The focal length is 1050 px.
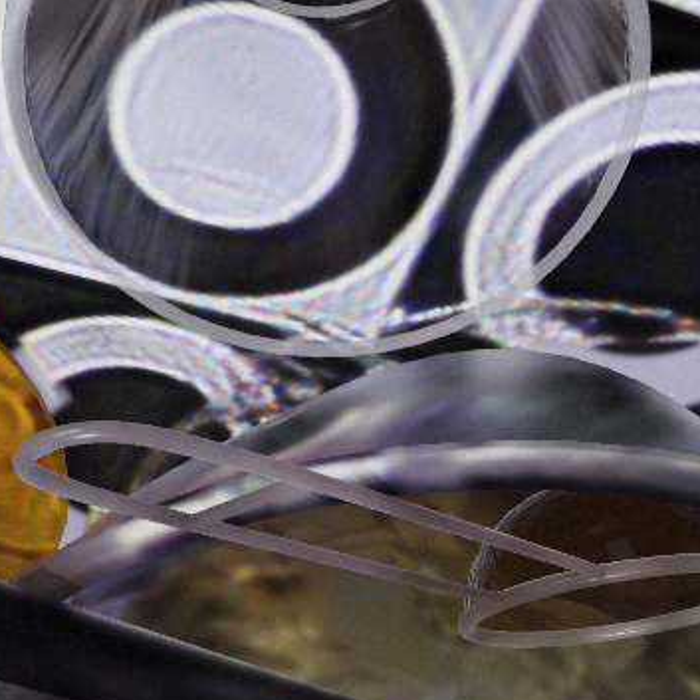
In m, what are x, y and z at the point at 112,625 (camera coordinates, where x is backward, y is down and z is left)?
(-0.180, 0.048, 0.041)

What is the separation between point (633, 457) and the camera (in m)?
0.162

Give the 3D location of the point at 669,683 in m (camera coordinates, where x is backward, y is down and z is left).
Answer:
(-0.295, 0.094, -0.090)

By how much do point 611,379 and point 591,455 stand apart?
0.071m

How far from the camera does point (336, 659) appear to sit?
1.066 ft

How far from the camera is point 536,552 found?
7.80 inches

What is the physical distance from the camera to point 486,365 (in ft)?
0.736

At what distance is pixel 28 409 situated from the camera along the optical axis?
0.837 feet

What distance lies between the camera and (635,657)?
0.990ft

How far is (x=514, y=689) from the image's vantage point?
1.054ft

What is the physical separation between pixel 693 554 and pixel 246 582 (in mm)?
133

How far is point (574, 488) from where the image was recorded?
16.6 cm

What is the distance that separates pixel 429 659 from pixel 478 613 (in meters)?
0.090
